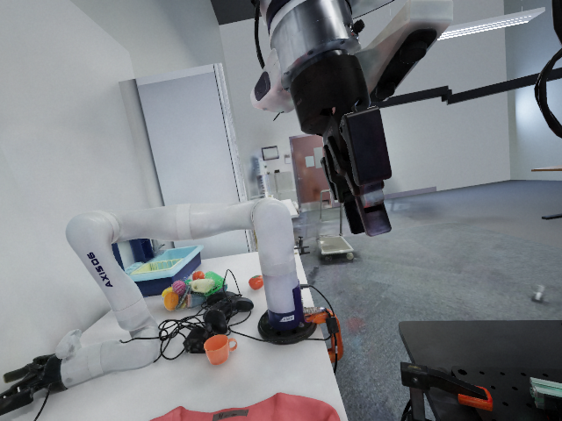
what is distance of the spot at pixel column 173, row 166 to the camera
55.0 inches.
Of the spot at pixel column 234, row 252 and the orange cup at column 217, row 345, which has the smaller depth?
The orange cup at column 217, row 345.
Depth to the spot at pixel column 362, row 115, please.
7.9 inches.
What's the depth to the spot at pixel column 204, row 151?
54.7 inches.
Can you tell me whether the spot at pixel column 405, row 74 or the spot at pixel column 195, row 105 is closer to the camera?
The spot at pixel column 405, row 74.
